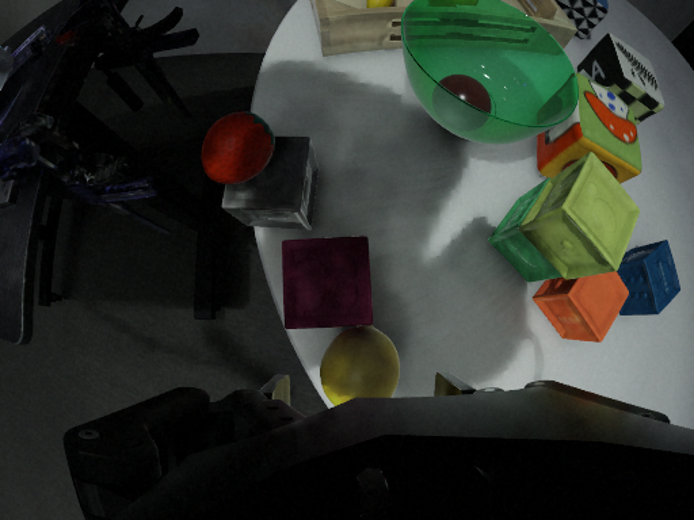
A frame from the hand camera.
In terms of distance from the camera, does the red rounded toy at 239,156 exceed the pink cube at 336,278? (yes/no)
no

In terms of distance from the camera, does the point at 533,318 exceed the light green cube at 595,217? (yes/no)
yes

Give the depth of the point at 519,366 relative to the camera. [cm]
around 22.9 cm

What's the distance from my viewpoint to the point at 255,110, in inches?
around 10.4 in

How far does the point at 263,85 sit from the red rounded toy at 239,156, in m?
around 0.155 m

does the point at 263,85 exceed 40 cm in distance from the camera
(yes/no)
no

